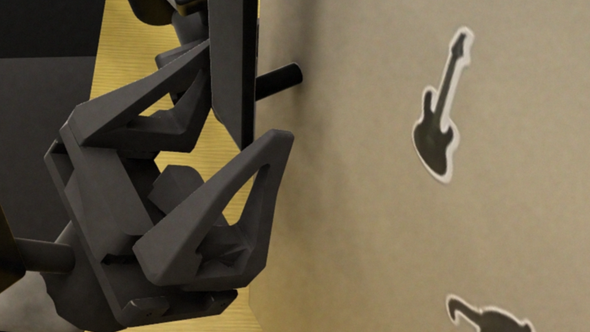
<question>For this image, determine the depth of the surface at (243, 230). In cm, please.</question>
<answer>approximately 34.0 centimeters</answer>
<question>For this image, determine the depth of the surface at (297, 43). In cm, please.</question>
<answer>approximately 31.3 centimeters</answer>
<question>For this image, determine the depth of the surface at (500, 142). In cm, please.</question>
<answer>approximately 21.3 centimeters</answer>
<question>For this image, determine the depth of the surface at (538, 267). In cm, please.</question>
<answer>approximately 22.1 centimeters</answer>
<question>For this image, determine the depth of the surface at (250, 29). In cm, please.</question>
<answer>approximately 26.0 centimeters</answer>
